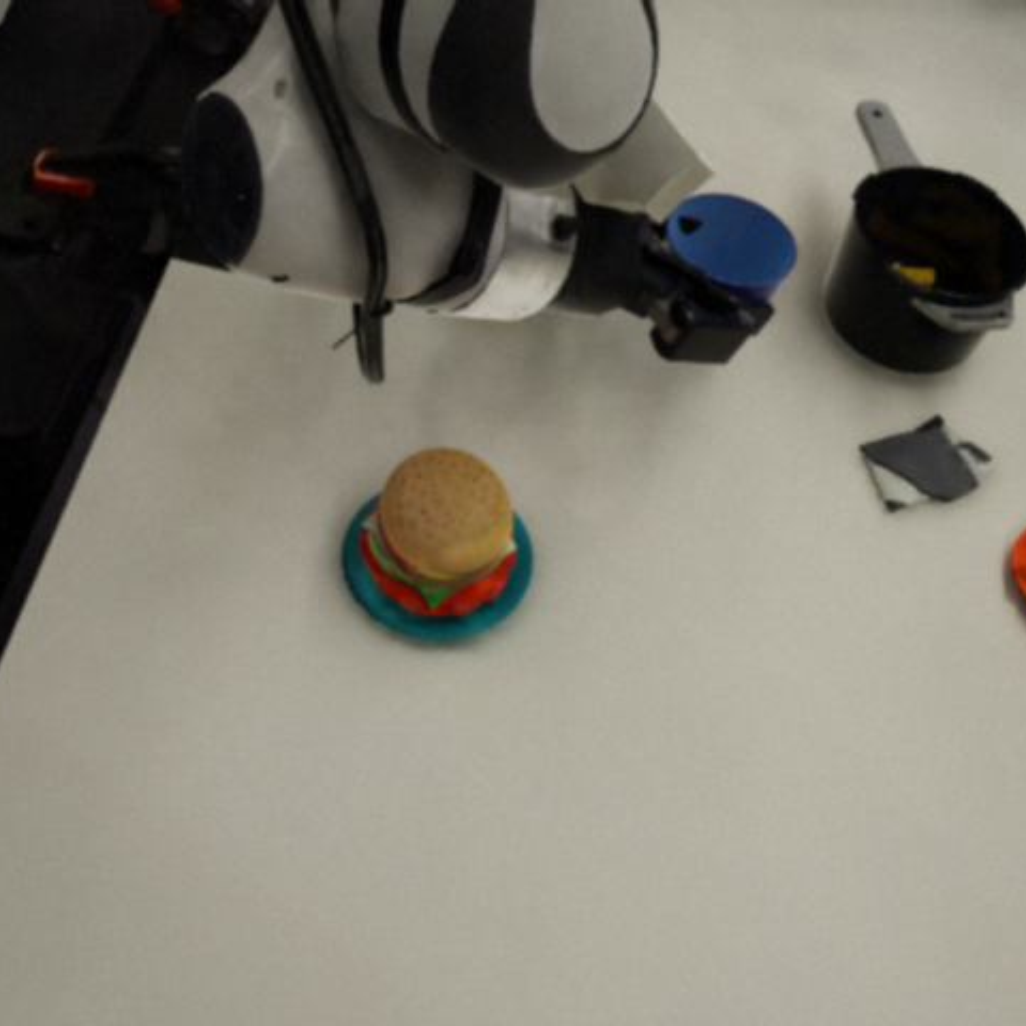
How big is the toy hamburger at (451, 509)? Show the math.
Physical size ≈ 6.5 cm
Opposite edges: (381, 509), (513, 509)
Apparent size = 513 − 381 = 132 px
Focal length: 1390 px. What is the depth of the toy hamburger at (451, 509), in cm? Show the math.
Distance = focal length × physical size / apparent size = 1390 × 6.5 / 132 = 68.4 cm
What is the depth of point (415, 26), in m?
0.534
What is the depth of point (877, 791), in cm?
70.5
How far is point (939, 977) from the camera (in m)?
0.654
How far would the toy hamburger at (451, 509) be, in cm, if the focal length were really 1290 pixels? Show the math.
Distance = focal length × physical size / apparent size = 1290 × 6.5 / 132 = 63.5 cm
